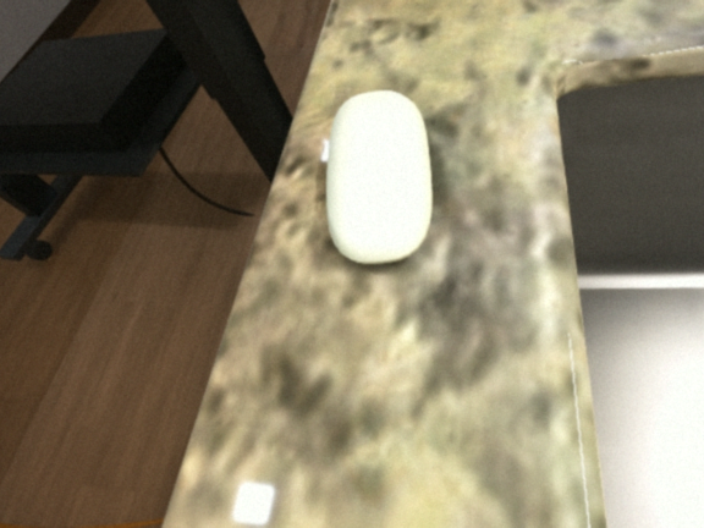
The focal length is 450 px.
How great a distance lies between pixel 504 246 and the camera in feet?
0.365

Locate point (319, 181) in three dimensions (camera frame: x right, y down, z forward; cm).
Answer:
(-1.0, -2.6, 14.4)

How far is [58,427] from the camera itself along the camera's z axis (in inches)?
46.62

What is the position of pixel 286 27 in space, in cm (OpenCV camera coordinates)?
(-27.3, -101.2, 194.9)

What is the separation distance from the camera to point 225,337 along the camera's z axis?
12.3 centimetres

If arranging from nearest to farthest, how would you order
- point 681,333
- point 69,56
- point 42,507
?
point 681,333 → point 42,507 → point 69,56

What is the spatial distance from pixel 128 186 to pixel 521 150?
1.753 meters

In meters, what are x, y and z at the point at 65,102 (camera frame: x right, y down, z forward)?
(-0.685, -0.390, 1.142)

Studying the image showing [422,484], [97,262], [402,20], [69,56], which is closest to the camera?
[422,484]

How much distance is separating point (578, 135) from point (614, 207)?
1.94 inches

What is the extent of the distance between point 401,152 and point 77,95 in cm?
127.8

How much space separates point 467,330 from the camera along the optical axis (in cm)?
10.2

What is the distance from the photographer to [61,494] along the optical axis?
108.0cm

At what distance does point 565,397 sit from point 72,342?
4.908ft

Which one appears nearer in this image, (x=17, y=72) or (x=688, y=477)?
(x=688, y=477)

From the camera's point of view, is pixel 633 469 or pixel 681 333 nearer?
pixel 633 469

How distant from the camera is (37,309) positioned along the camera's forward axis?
1442 millimetres

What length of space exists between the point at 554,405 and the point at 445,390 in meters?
0.022

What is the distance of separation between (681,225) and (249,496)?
0.213 metres

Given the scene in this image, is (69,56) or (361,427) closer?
(361,427)

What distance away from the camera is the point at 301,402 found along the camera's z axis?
0.106 m

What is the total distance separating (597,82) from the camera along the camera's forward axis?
0.144 metres

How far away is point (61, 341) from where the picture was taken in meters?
1.340
